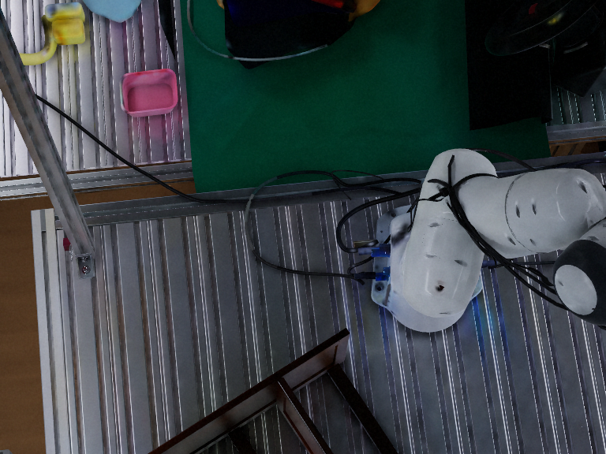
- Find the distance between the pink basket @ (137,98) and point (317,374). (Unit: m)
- Point (317,374) lies at a distance from the pink basket @ (137,98) of about 0.61m.
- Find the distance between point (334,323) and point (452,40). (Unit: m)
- Point (452,40) lies at a distance from point (334,323) of about 0.59m.
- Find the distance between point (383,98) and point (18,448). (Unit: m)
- Point (18,448) lies at a distance from point (383,98) of about 1.16m.
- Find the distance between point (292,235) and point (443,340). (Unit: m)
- Point (443,340) lies at a distance from point (292,235) of about 0.32m.
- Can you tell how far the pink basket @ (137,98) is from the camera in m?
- The camera is separated from the pink basket @ (137,98) by 2.50m.
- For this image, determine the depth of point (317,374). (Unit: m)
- Looking through the camera, point (317,374) is about 2.29m away.
